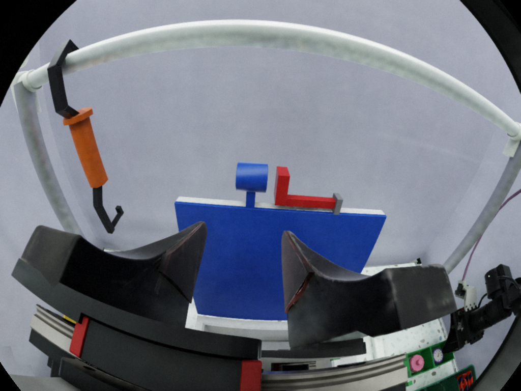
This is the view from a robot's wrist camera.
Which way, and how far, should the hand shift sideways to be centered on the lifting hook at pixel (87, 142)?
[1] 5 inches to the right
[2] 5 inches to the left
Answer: [2] 5 inches to the left
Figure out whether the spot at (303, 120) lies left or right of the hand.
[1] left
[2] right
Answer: [2] right
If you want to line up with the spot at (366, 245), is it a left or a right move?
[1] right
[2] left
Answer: [1] right
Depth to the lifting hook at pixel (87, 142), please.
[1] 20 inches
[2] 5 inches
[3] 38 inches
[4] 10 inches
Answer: [2] 5 inches
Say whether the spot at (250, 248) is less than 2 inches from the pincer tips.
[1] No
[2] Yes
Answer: [1] No
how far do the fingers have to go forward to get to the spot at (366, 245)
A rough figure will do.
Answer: 1 inch.
